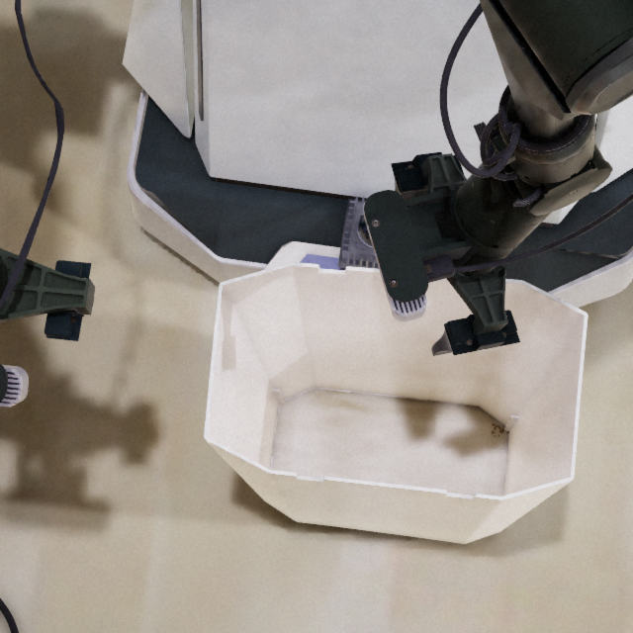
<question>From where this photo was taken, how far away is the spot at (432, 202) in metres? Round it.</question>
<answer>1.2</answer>
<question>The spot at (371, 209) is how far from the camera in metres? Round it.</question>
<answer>1.1</answer>
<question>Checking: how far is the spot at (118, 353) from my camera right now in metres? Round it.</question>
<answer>1.9</answer>
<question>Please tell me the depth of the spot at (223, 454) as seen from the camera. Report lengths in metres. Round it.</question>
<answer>1.4</answer>
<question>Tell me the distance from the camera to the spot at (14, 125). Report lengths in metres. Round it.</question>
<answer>1.9</answer>
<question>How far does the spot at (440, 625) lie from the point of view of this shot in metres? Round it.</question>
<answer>1.8</answer>
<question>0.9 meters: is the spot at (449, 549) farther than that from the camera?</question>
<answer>Yes.</answer>
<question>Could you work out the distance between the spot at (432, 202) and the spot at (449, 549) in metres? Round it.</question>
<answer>0.7</answer>
